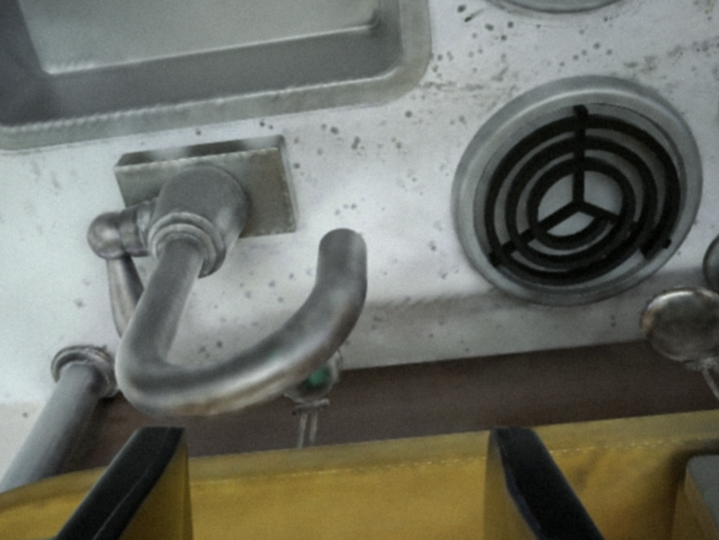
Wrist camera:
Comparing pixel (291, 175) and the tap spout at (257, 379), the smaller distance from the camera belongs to the tap spout at (257, 379).
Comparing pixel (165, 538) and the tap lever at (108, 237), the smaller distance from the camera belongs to pixel (165, 538).
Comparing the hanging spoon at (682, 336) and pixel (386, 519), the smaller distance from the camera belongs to pixel (386, 519).
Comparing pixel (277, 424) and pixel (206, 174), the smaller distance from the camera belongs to pixel (206, 174).
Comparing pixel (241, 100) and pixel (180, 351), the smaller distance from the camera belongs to pixel (241, 100).
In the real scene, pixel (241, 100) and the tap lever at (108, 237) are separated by 97 mm, point to point.
